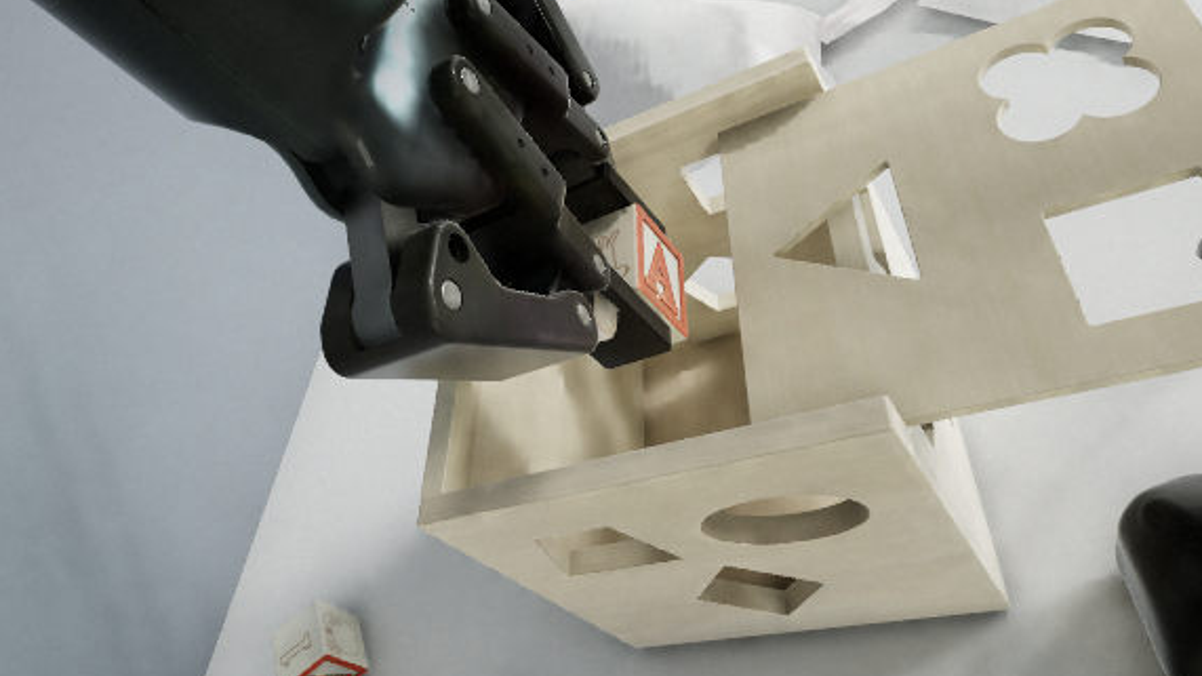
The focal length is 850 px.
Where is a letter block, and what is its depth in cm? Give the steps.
Location: (314, 647)
Edges: (273, 652), (361, 641)
Size in the image = sqrt((361 - 273)**2 + (652 - 641)**2) = 89 px
True size ~ 4.1 cm
Depth = focal length * true size / size in the image = 850 * 4.1 / 89 = 39.2 cm
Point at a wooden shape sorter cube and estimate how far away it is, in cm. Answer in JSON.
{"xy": [796, 373], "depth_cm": 22.9}
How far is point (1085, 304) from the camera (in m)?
0.325
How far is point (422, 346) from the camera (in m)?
0.146
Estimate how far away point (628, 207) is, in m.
0.240
